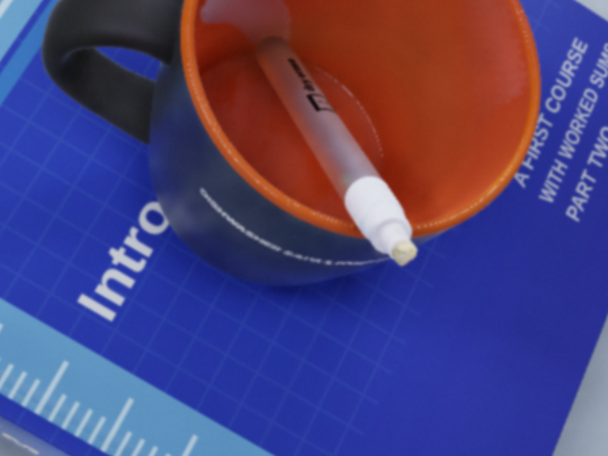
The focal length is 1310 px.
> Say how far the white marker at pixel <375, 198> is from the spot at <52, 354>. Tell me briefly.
Approximately 11.5 cm.
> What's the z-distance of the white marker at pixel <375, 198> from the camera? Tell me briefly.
28.1 cm or so.
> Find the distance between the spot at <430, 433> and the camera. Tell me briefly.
37.6 cm or so.
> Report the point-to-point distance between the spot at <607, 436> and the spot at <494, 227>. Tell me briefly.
They're about 8.7 cm apart.
